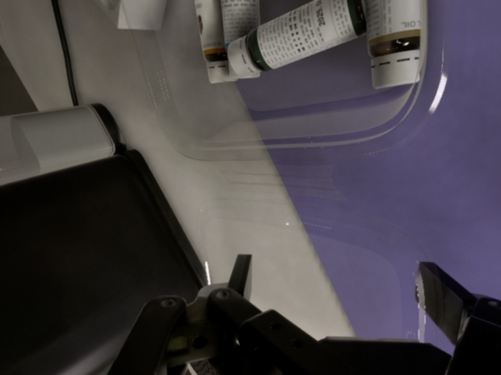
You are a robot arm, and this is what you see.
side offset from the jaws to the white bottle at [279, 49]: Left 1 inch.
lateral and vertical TCP move to point [246, 48]: Left 2 inches / up 5 inches.
distance from fingertips to point [239, 67]: 5 inches.
required vertical fingertip shift to the white bottle at [279, 49], wrist frame: Up 5 inches.
